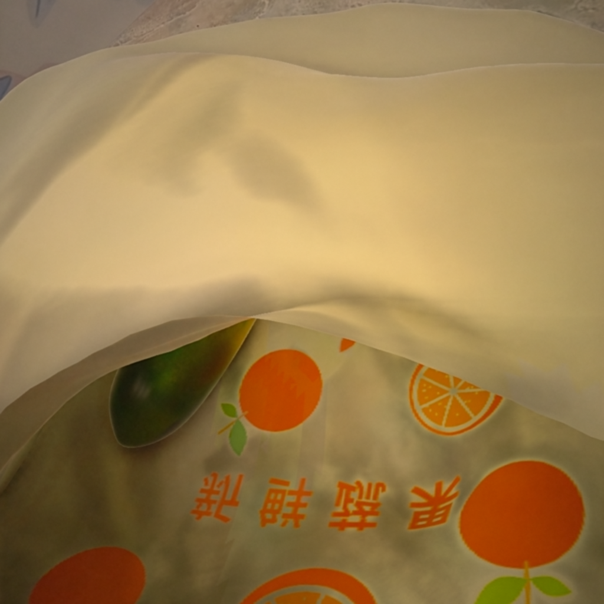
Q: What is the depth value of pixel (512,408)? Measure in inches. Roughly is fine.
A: 10 inches
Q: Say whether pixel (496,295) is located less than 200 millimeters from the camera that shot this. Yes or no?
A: Yes
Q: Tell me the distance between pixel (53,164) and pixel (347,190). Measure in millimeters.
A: 111 millimeters
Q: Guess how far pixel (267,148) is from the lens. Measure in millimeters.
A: 149 millimeters
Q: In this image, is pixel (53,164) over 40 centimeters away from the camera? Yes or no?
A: No
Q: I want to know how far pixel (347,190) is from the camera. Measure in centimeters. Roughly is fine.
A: 14 centimeters
